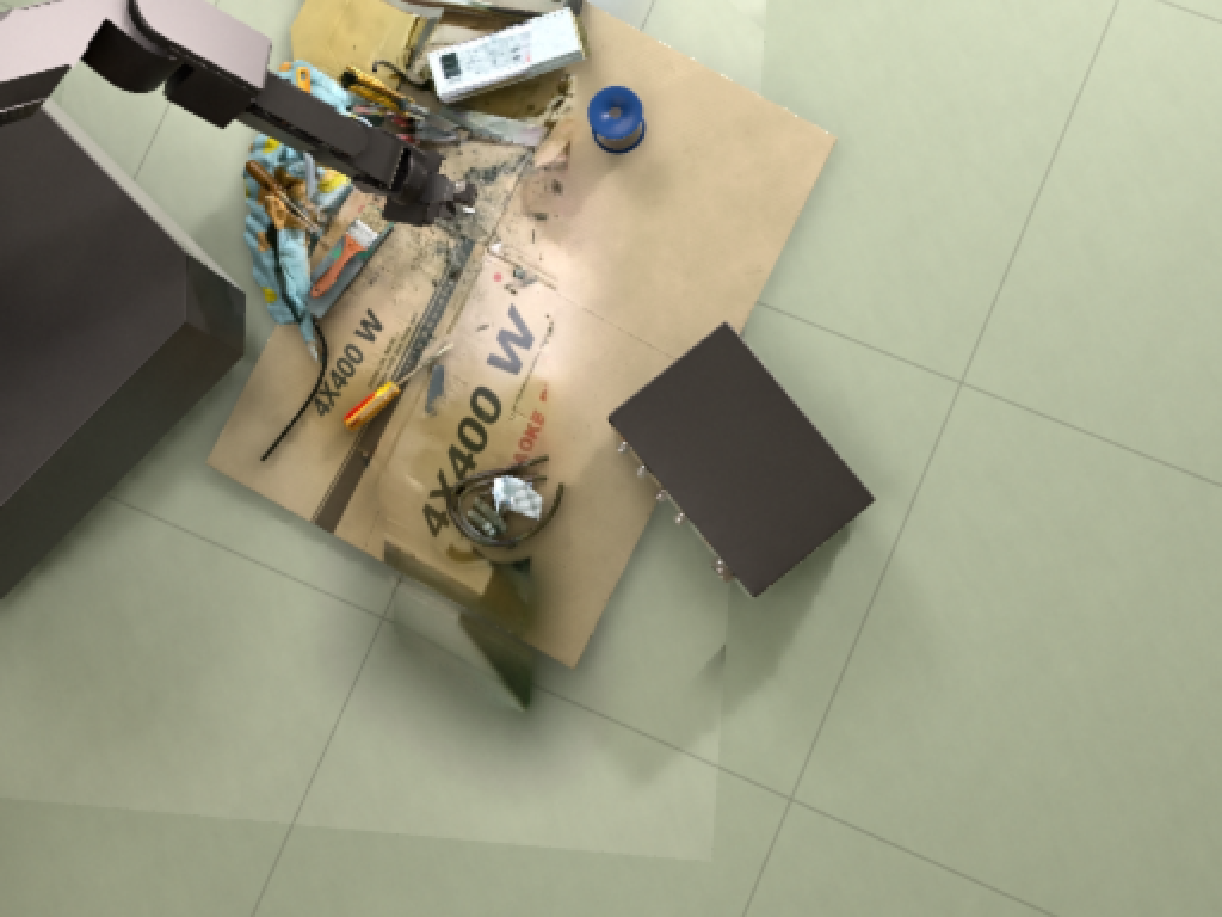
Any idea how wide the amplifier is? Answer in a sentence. The width of the amplifier is about 0.20 m.
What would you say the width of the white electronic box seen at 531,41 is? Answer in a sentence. The real width of the white electronic box seen at 531,41 is roughly 0.07 m.
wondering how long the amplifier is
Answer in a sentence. Lengthwise, the amplifier comes in at around 0.30 m.
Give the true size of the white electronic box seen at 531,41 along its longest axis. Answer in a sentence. Measured along its longest side, the white electronic box seen at 531,41 is about 0.24 m.
